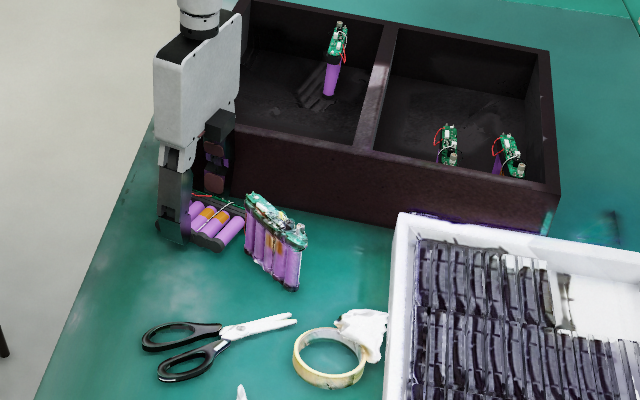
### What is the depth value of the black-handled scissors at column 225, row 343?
1.12 metres.

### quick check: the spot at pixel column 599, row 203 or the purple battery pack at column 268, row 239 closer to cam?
The purple battery pack at column 268, row 239.

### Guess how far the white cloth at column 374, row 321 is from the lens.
1.15 metres.

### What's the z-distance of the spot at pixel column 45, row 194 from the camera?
2.56 metres.

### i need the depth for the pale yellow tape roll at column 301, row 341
1.13 metres.

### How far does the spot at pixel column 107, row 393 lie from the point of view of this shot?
1.05 metres.

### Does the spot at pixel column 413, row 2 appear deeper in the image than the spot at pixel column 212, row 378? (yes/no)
Yes.

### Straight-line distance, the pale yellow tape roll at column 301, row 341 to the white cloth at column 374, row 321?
0.10 metres.

